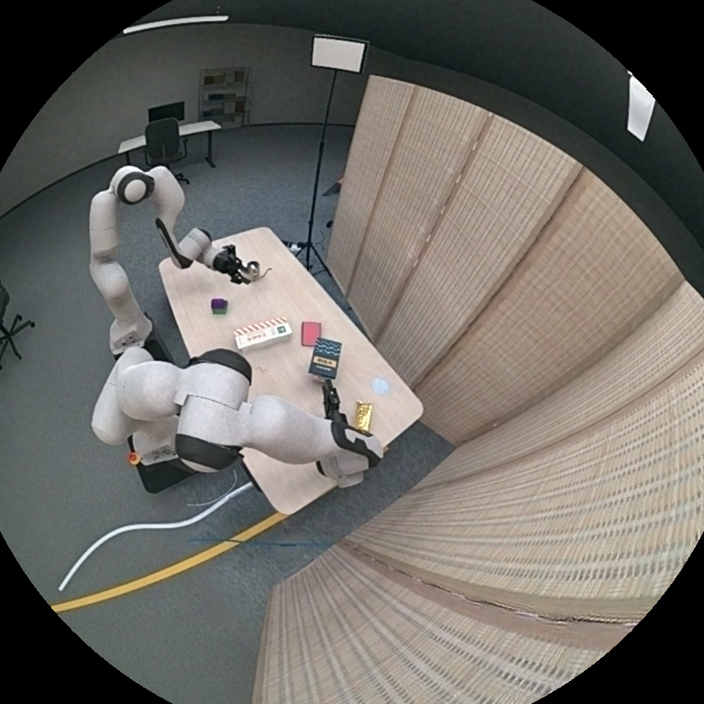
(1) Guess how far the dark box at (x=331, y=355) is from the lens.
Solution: 961 mm.
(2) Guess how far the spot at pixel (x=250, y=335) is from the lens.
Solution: 1013 mm.
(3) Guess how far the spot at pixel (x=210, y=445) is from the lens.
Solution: 351 mm.
